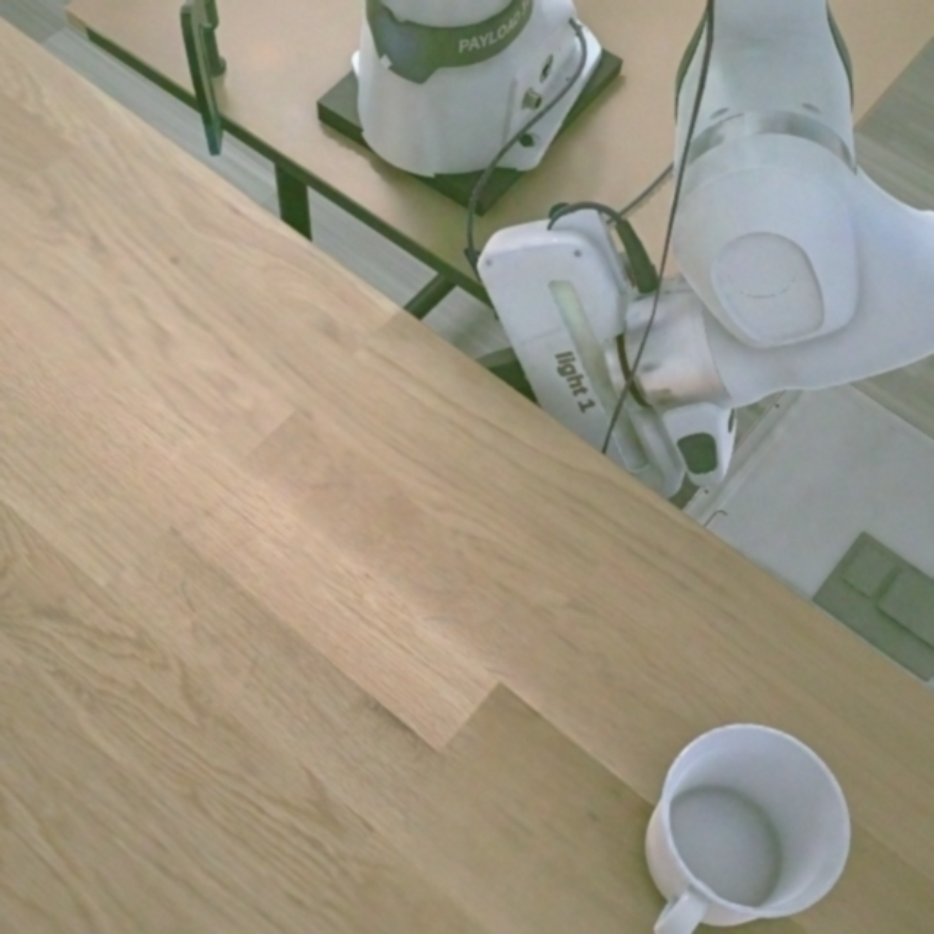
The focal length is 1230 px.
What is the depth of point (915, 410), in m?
1.837
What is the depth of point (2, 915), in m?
0.587
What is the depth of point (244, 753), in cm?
63.0
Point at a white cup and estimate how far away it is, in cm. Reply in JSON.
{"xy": [743, 806], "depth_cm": 62.5}
